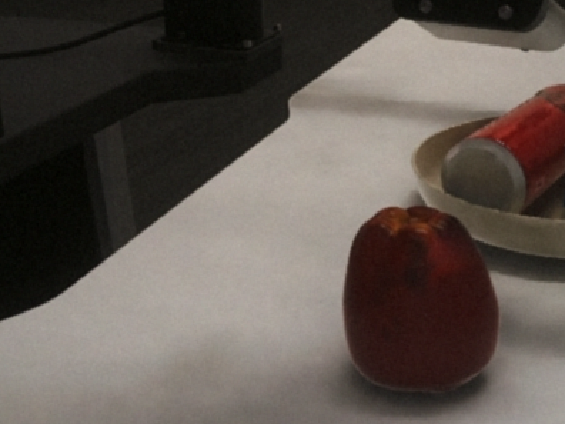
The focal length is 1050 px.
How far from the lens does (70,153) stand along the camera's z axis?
0.971m

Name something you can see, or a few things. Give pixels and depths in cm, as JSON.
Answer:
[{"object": "dark red fruit", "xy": [405, 296], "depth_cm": 46.4}]

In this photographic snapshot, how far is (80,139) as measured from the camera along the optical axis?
88.2cm

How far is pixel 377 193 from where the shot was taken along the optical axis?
2.368 ft

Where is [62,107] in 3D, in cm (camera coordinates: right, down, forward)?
(-18.1, -8.6, 86.6)

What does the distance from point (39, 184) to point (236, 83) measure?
0.674 feet

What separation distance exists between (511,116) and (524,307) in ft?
0.503

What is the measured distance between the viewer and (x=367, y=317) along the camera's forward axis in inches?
18.66

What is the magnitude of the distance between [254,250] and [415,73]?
415 millimetres

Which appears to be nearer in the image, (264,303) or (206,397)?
(206,397)

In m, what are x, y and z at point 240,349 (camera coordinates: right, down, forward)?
(-0.021, 0.070, 0.534)

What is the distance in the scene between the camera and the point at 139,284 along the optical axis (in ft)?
1.989

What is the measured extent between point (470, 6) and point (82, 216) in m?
0.610

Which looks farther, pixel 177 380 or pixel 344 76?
pixel 344 76

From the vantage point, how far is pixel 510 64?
1.017 m

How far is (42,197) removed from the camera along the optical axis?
94.2cm

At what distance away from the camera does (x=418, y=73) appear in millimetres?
1000

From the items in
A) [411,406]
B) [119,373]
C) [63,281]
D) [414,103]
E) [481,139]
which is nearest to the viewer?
[411,406]
